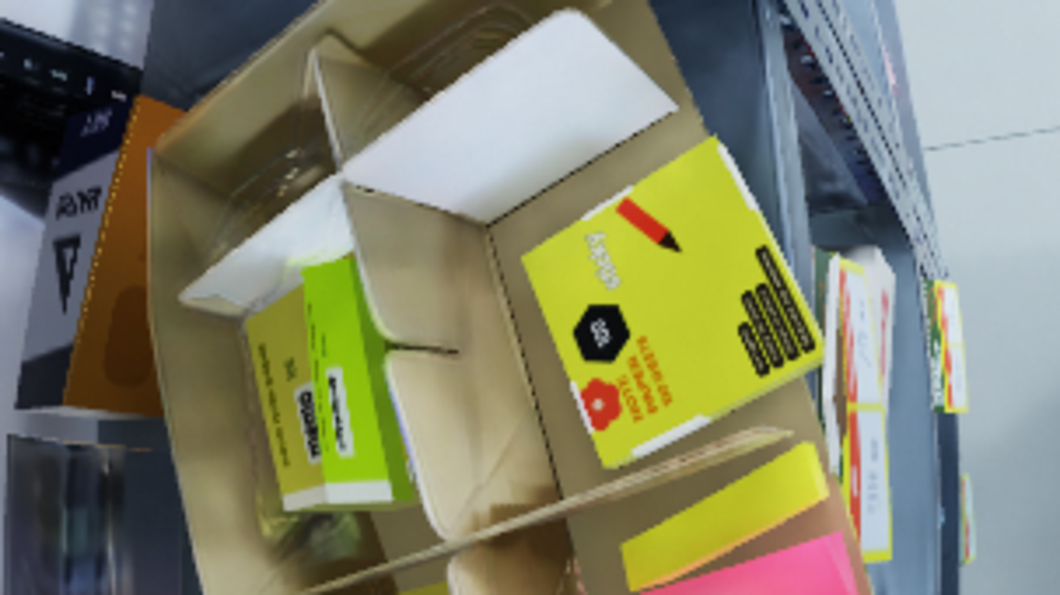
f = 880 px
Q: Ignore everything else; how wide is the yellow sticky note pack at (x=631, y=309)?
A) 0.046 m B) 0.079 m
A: B
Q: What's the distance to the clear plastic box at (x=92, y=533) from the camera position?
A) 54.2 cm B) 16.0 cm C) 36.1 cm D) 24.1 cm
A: C
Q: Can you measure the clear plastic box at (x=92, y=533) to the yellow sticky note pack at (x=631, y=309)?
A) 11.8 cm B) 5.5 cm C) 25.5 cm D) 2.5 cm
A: C
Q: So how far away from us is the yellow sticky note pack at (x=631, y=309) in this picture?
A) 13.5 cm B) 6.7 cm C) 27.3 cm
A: C
